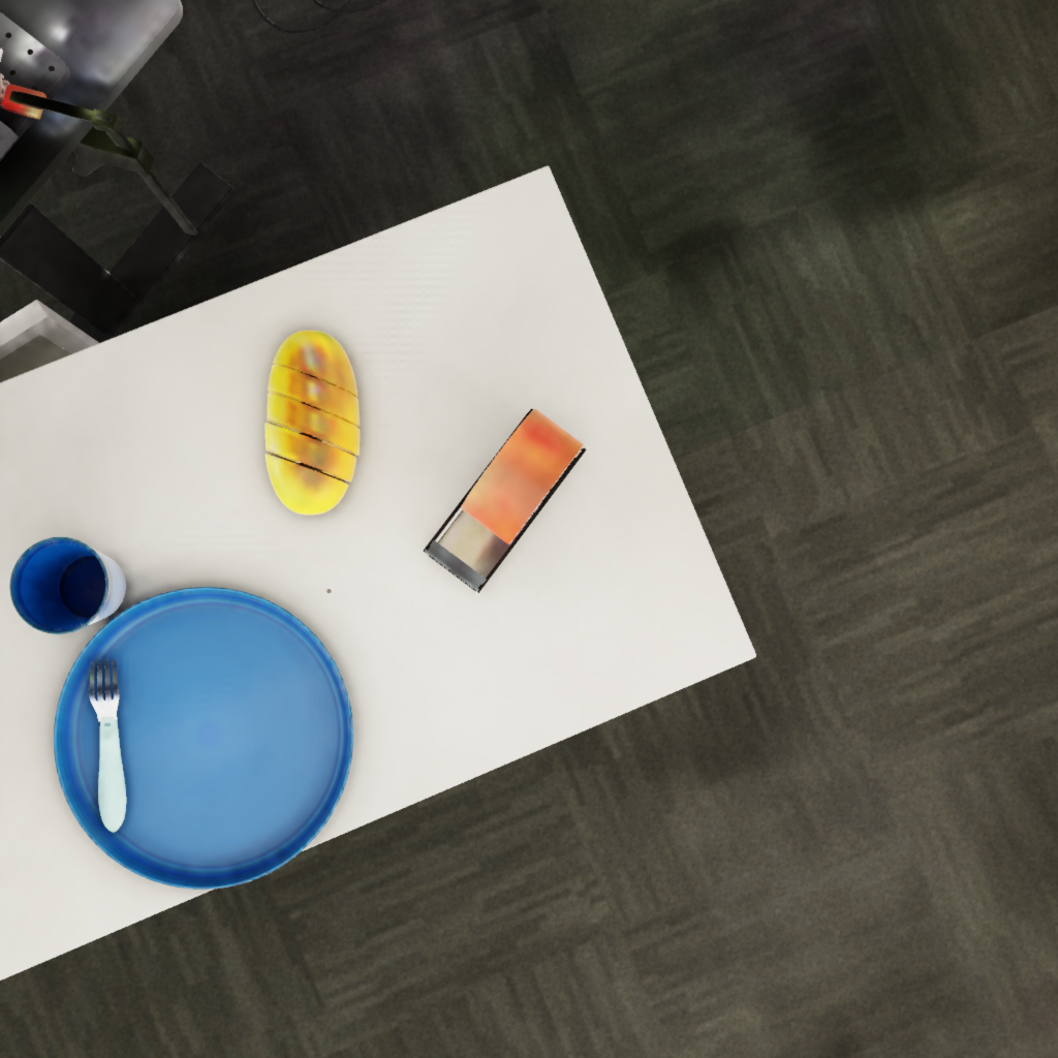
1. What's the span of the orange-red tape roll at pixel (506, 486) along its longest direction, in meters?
About 0.146 m, I think.
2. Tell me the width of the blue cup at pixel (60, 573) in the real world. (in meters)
Approximately 0.083 m.
